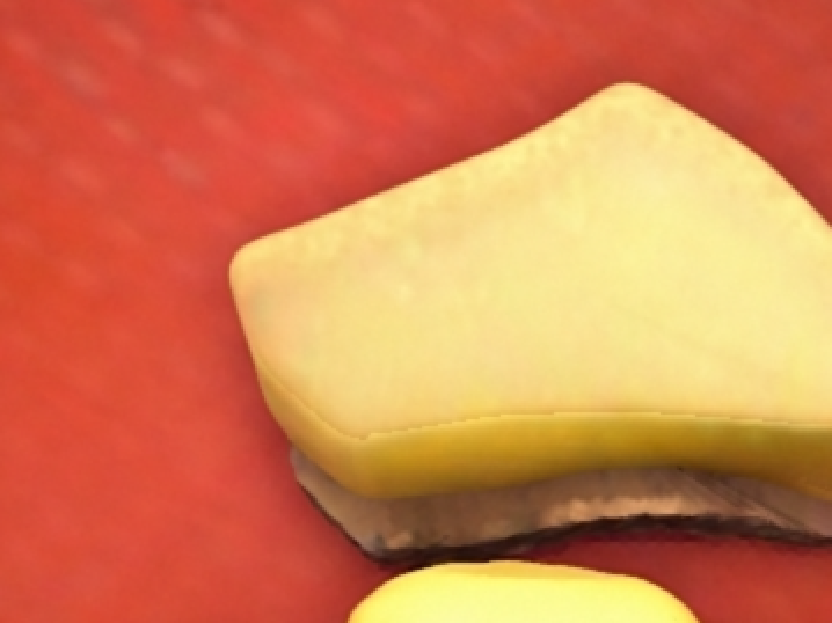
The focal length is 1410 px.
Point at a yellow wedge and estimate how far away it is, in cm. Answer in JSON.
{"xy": [670, 323], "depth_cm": 13.0}
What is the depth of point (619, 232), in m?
0.131
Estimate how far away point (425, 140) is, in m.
0.159
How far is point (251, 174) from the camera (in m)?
0.158
